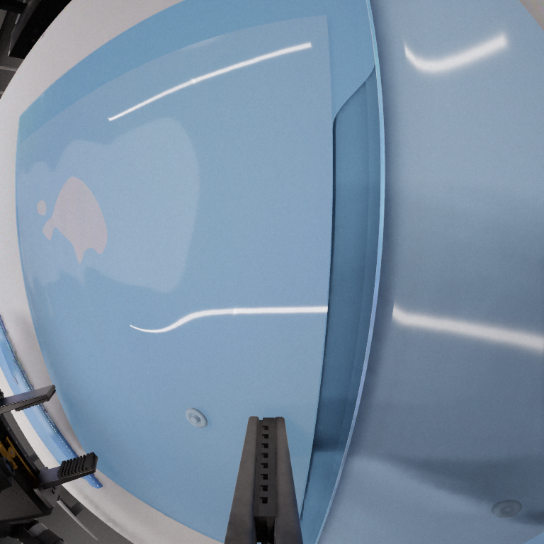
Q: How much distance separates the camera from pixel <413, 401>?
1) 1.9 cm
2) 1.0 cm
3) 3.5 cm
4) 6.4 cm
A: 4
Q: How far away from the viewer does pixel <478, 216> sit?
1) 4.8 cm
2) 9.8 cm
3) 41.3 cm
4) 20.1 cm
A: 1
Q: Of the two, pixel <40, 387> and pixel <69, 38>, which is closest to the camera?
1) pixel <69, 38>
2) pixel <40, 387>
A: 1
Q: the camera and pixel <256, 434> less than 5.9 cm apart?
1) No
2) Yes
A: 1
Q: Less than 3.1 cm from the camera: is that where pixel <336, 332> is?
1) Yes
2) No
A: 2
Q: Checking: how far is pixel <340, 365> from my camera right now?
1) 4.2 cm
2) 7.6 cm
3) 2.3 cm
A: 2
